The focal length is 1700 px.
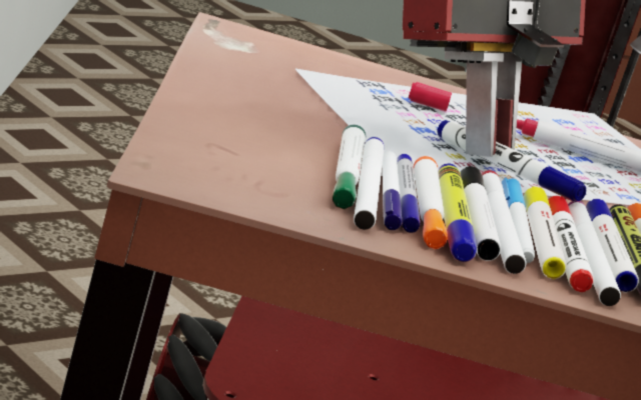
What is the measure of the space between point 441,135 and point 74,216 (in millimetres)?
1696

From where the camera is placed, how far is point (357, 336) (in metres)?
1.959

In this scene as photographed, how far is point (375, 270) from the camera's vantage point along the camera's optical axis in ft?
3.553

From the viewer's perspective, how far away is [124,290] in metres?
1.099

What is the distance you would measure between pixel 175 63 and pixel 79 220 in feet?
5.364

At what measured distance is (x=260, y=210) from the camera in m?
1.083

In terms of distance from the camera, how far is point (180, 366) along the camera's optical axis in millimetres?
2171

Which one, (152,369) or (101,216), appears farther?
(101,216)

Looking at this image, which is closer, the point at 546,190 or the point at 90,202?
the point at 546,190

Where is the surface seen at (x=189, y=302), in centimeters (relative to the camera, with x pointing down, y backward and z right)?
(16.5, -274.0, -21.0)

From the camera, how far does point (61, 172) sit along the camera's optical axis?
3.096 m

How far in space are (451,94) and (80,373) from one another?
0.424 meters

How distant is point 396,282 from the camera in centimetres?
108.5

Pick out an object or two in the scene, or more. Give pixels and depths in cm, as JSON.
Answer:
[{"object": "yellow-capped marker", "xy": [550, 252], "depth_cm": 111.4}, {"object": "white marker", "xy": [511, 161], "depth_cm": 126.2}]

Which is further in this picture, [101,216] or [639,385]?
[101,216]

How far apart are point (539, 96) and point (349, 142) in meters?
0.875

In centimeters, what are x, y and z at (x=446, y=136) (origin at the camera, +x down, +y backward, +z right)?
(-4.9, -130.9, 9.7)

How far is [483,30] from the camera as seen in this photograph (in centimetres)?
123.5
